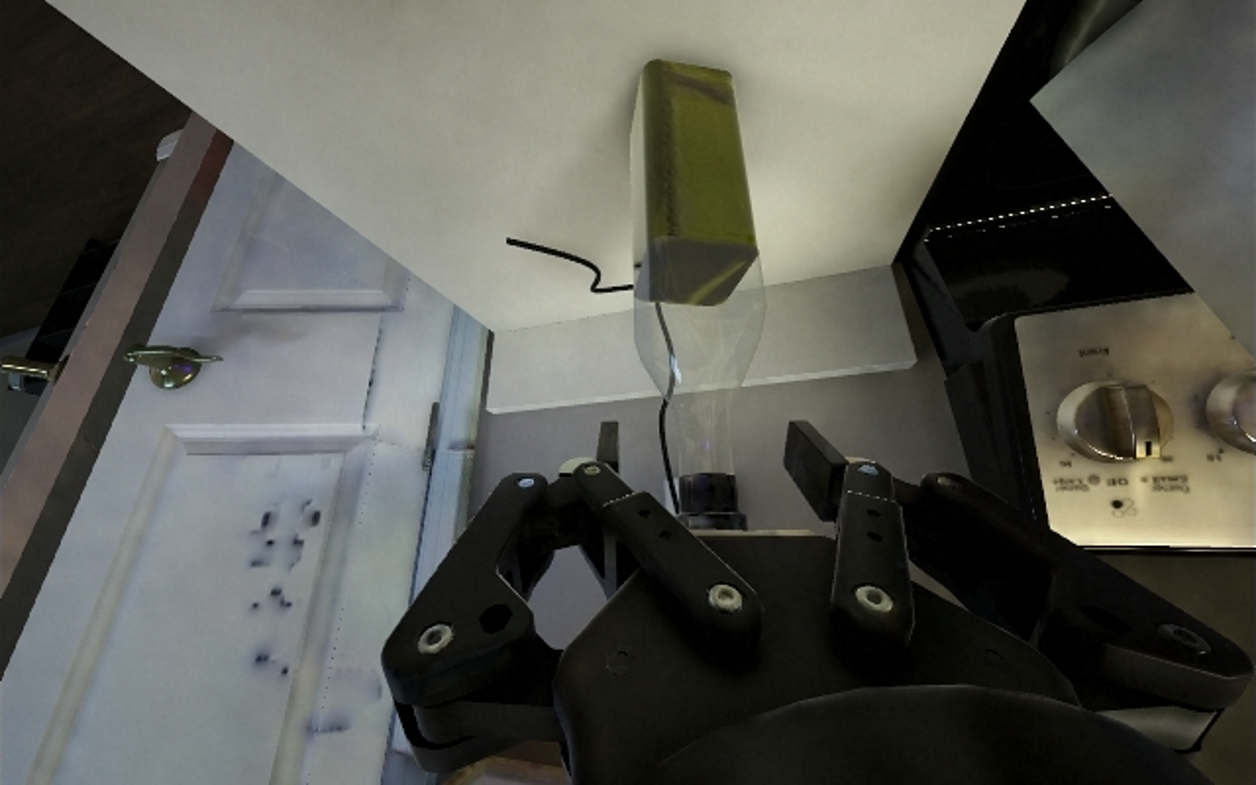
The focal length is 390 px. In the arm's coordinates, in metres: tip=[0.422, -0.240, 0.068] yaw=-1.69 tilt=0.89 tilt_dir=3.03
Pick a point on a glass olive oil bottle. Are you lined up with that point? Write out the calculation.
Glass olive oil bottle: pixel (693, 246)
Where the gripper would land, going straight down: (696, 392)
Offset right in the image ≈ 0.001 m
Offset up in the image ≈ 0.015 m
Image right, in the arm's axes = (cos(yaw), sin(yaw)) = (cos(-1.69), sin(-1.69)) = (-0.119, -0.993)
Image up, in the arm's axes = (-sin(yaw), cos(yaw)) = (0.993, -0.119)
Move = offset right * image right + offset up * image up = 0.001 * (-0.119, -0.993) + 0.015 * (0.993, -0.119) = (0.015, -0.003) m
Goal = tip + move = (0.422, -0.240) + (0.015, -0.003) = (0.437, -0.243) m
Distance to move = sqrt(0.015^2 + (-0.003)^2) = 0.015 m
Lined up (within 0.02 m)? 0.015 < 0.02, so yes
